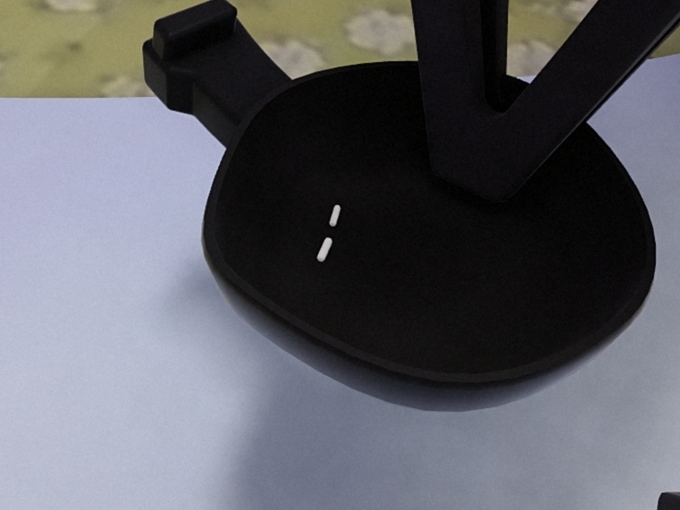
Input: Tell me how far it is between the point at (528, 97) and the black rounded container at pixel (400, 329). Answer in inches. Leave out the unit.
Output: 1.7
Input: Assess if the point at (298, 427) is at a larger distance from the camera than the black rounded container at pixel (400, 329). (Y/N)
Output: Y
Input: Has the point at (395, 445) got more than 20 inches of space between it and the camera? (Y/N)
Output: N
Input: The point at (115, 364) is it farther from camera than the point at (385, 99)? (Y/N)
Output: Y
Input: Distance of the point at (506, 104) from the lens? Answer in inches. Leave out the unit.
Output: 7.3
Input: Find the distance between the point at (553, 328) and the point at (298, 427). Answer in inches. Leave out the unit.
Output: 3.2
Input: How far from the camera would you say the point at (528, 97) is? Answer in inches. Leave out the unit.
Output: 6.7
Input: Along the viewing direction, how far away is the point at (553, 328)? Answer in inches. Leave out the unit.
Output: 6.5
